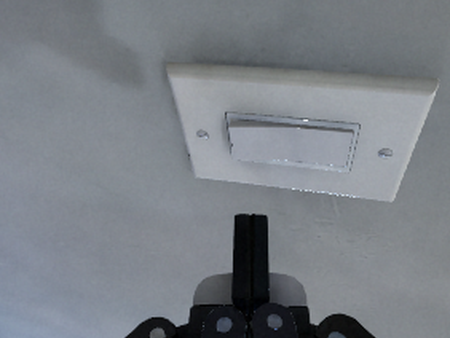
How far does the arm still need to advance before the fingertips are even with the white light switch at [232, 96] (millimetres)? 58mm
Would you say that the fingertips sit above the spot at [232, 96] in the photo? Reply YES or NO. NO
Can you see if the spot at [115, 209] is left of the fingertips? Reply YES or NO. YES
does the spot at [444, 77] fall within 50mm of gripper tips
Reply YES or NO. NO
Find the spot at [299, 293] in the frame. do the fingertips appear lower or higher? higher
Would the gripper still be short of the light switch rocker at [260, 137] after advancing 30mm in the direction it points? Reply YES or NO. YES
